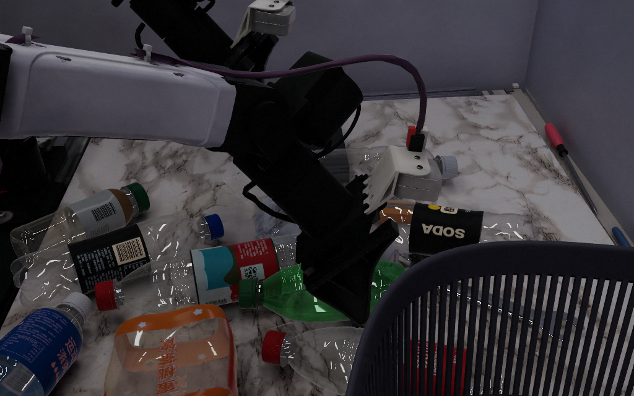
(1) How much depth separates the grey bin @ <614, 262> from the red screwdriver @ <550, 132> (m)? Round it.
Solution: 0.72 m
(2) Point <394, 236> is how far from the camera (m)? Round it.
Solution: 0.62 m
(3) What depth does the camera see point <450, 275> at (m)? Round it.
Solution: 0.35 m
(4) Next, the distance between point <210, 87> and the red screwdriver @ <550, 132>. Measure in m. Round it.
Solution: 0.70 m
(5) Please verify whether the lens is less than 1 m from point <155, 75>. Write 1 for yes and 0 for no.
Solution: 1
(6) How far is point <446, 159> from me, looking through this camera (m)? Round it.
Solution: 0.92 m
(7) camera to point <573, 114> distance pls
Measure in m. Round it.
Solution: 1.02 m
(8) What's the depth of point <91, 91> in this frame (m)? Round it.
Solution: 0.45 m
